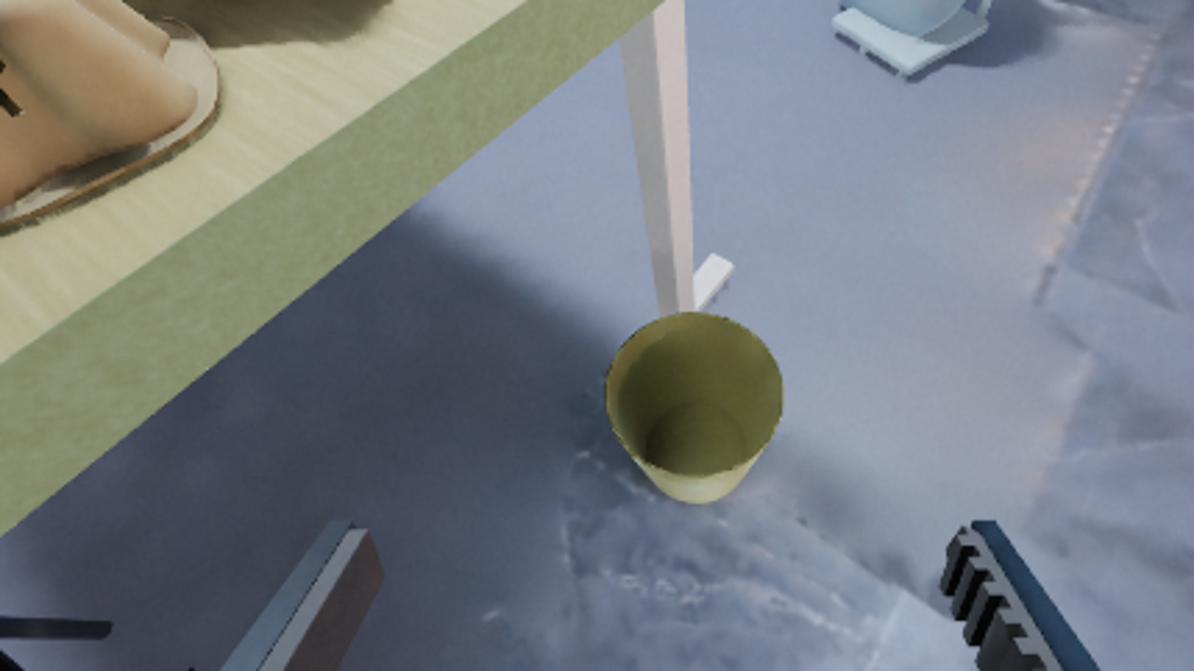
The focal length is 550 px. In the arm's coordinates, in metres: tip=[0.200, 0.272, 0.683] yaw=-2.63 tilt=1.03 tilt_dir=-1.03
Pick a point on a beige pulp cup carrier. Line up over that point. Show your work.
Beige pulp cup carrier: at (1, 171)
Where the gripper would land: (701, 635)
Gap right in the image ≈ -0.216 m
Gap up in the image ≈ 0.118 m
Image right, in the arm's axes = (cos(yaw), sin(yaw)) = (cos(-2.63), sin(-2.63)) = (-0.872, -0.490)
Image up, in the arm's axes = (-sin(yaw), cos(yaw)) = (0.490, -0.872)
Move = gap right * image right + gap up * image up = -0.216 * (-0.872, -0.490) + 0.118 * (0.490, -0.872) = (0.246, 0.003) m
Goal = tip + move = (0.200, 0.272) + (0.246, 0.003) = (0.446, 0.275) m
Length of the move = sqrt(0.246^2 + 0.003^2) = 0.246 m
Lined up before the move (within 0.02 m)? 0.246 >= 0.02, so no
